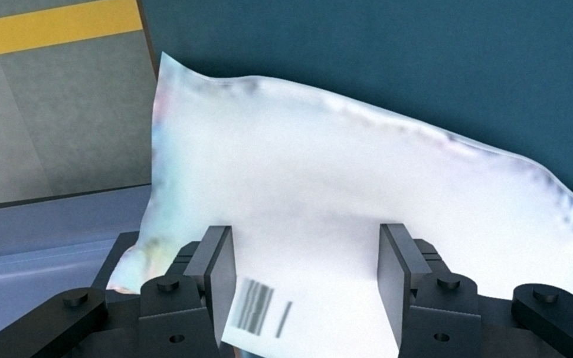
At what distance from the camera does the surface at (x=72, y=319) appear? I need it in inches. Just the number.
Answer:
3.9
What's the distance between the surface at (x=259, y=321) and the surface at (x=376, y=114)? I need it in inches. Just the number.
Answer:
3.1
For this image, is the surface at (x=509, y=111) less than 10 inches away from the camera?
Answer:
Yes.
